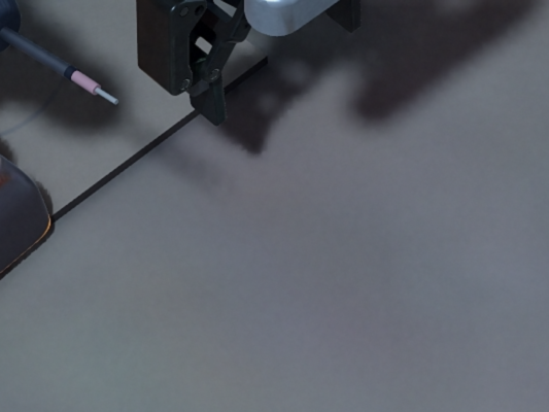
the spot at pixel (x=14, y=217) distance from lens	126 centimeters.
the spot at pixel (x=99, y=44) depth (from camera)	138 centimeters.
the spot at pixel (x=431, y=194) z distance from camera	130 centimeters.
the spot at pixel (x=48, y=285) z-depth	128 centimeters.
